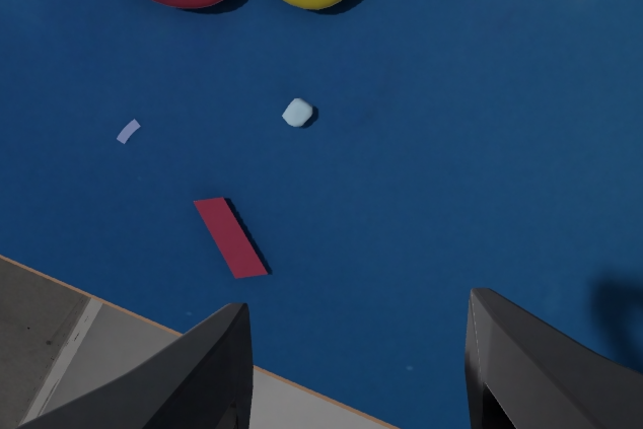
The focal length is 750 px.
### left or right to line up w/ the dark red scrap at pixel x=251, y=265? Format: JSON
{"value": "left"}

### to get to the point at x=425, y=340, which way does the gripper go and how far on each axis
(in centimetres) Format: JSON Use signs: + is right and down and forward.
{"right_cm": 2.4, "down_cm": 9.7, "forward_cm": 12.7}

### Determine if the point at x=411, y=380 is positioned left of the end effector. Format: JSON
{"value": false}

### As the gripper's camera sees it, which way, up or down, to aim at the point at x=411, y=380? Format: JSON
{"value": "down"}

### How far forward, along the gripper's axis, is the dark red scrap at pixel x=251, y=265 from the tips of the jaws? (in centimetres) Format: JSON
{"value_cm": 12.9}

